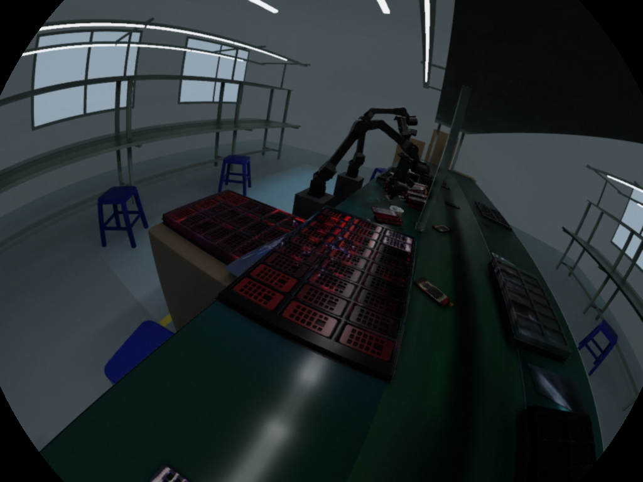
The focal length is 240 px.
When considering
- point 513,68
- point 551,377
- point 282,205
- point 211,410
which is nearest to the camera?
point 211,410

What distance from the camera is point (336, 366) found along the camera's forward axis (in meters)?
0.399

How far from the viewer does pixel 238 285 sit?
19.85 inches

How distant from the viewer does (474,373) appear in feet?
1.334

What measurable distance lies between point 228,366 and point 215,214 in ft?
2.222

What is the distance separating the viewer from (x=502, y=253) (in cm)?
99.0

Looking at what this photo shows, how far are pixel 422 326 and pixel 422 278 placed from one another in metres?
0.190

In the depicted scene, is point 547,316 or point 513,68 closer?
point 513,68

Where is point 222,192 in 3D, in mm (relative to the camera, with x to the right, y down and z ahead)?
(-471, -232, 1078)

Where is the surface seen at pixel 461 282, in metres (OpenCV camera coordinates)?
(0.464, 0.139, 0.708)

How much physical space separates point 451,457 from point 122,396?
54.7 centimetres

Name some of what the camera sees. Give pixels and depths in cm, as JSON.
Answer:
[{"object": "black trays", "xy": [540, 314], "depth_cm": 54.8}, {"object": "keypad housing", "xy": [345, 337], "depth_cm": 44.2}]

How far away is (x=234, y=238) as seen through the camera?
778mm

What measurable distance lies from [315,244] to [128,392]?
0.596 m

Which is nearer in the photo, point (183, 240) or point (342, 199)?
point (183, 240)

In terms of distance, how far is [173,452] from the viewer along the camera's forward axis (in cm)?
20.1

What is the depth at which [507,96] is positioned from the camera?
55.1cm

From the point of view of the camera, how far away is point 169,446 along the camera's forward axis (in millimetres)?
206
